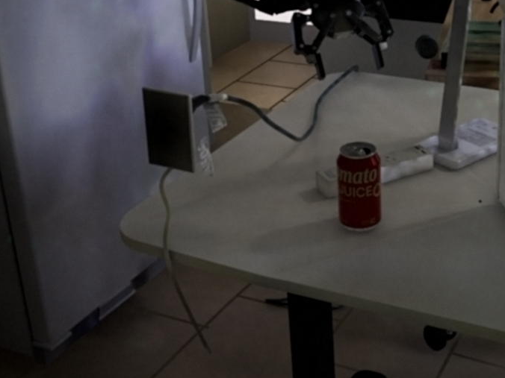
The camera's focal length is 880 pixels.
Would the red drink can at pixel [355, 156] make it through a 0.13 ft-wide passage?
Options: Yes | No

No

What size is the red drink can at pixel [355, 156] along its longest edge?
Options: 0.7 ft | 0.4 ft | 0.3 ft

0.4 ft

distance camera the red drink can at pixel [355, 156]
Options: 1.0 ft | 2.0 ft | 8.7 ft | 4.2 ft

4.2 ft

